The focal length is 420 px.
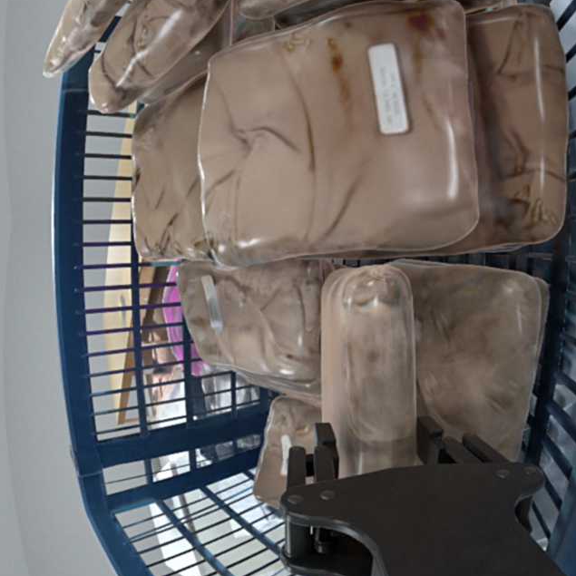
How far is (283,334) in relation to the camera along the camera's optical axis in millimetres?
312

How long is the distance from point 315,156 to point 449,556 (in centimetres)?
16.8

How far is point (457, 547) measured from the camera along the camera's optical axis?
0.287 ft

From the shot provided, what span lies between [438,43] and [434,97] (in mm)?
27

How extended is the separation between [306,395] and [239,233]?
184 mm

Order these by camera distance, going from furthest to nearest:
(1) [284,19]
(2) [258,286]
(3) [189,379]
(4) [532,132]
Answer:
(3) [189,379]
(2) [258,286]
(1) [284,19]
(4) [532,132]

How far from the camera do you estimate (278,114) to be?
0.638 feet

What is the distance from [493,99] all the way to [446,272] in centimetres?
9.6

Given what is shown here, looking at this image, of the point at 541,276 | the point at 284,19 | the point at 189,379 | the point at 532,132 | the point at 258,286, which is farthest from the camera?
the point at 189,379

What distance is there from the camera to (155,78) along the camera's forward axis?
0.740 ft

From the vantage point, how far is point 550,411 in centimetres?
17.8

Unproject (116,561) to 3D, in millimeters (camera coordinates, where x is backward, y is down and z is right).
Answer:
(-290, 238, -148)

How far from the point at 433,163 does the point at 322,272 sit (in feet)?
0.485

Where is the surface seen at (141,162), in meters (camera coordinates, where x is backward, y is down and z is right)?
(-0.305, -0.096, -0.115)

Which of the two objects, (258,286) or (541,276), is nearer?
(541,276)

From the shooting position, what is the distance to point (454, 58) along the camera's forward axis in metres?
0.158

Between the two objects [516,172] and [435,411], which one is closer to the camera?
[516,172]

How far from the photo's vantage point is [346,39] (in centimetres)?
17.3

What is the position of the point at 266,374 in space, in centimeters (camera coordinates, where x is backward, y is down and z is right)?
(-33.4, 6.9, -1.8)

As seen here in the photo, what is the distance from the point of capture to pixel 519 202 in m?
0.169

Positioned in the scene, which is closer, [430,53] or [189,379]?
[430,53]

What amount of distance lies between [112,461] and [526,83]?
1.455 feet

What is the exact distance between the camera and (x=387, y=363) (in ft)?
0.524
